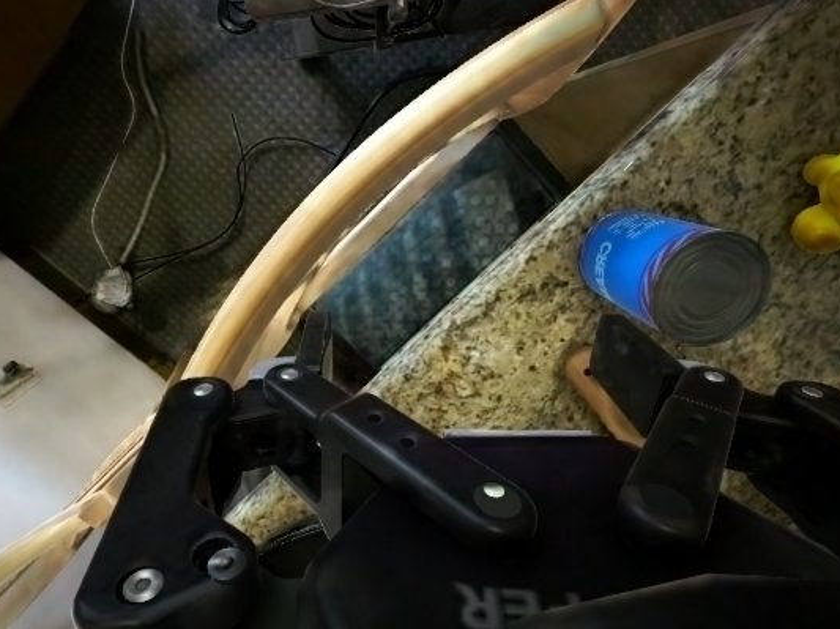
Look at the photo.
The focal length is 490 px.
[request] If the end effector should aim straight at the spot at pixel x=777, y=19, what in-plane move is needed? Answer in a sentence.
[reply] Before approaching the spot at pixel x=777, y=19, the arm must first move 274mm to the right and 121mm up.
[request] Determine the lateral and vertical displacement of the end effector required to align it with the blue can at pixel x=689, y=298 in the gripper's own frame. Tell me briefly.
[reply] Move 172mm to the right and 45mm down.
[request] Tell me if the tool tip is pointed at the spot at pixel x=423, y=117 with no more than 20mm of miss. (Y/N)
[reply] N.
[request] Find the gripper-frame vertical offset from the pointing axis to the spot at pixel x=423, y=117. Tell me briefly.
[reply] The gripper should go 58mm up.
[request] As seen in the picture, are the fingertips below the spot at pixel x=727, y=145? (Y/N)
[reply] Y.
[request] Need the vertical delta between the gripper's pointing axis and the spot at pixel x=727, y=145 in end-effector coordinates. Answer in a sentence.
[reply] In the end effector frame, the vertical misalignment between the approach axis and the spot at pixel x=727, y=145 is 34mm up.
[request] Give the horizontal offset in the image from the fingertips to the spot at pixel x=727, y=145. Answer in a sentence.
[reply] The side offset from the fingertips to the spot at pixel x=727, y=145 works out to 253mm to the right.
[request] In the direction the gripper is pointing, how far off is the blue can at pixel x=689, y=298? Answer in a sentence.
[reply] Ignoring sideways offset, the blue can at pixel x=689, y=298 is ahead of the fingertips along the gripper's pointing direction by 128mm.
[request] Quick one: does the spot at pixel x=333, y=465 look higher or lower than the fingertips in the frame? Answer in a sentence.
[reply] In the frame, the spot at pixel x=333, y=465 appears lower than the fingertips.
